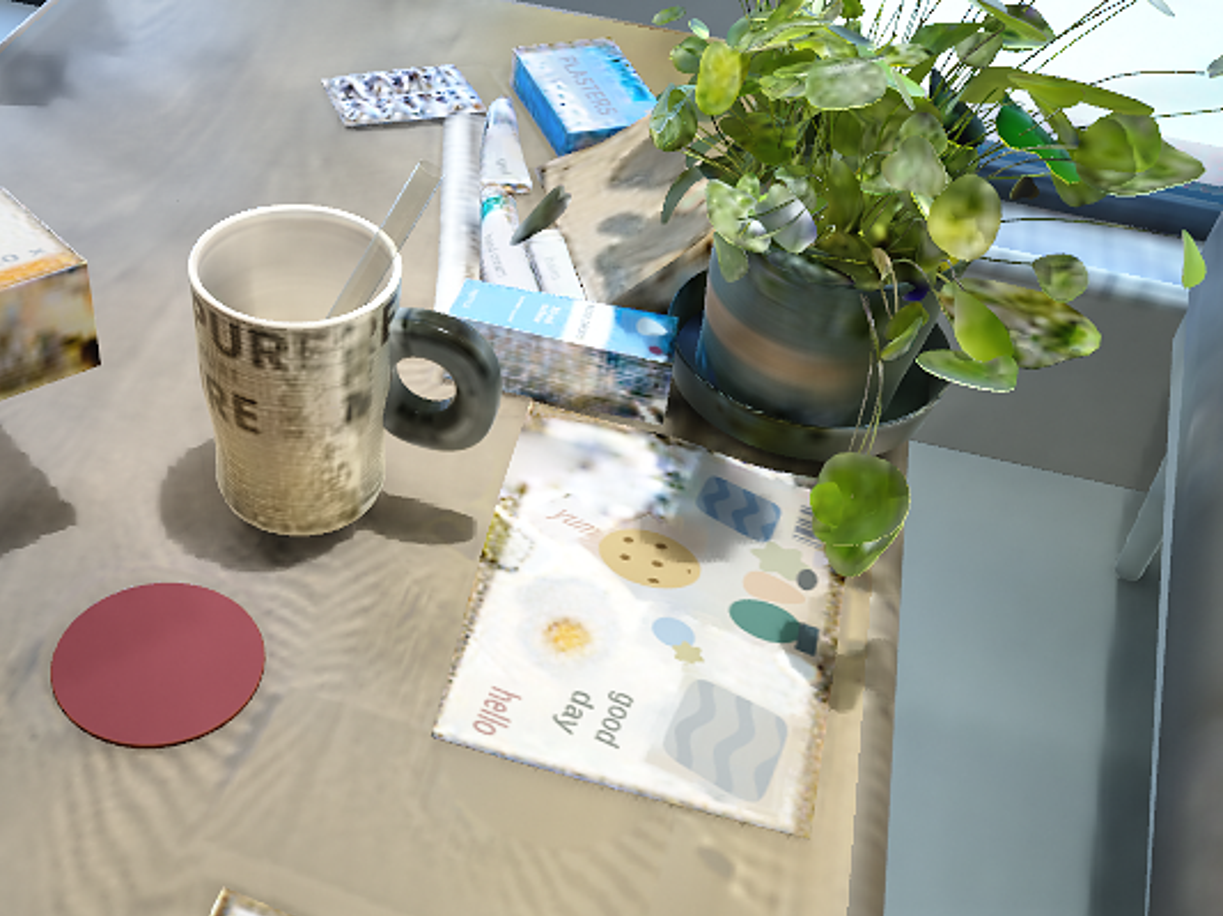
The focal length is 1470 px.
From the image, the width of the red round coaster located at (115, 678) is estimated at 8.8cm.
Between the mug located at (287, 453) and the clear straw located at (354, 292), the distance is 7.6cm.
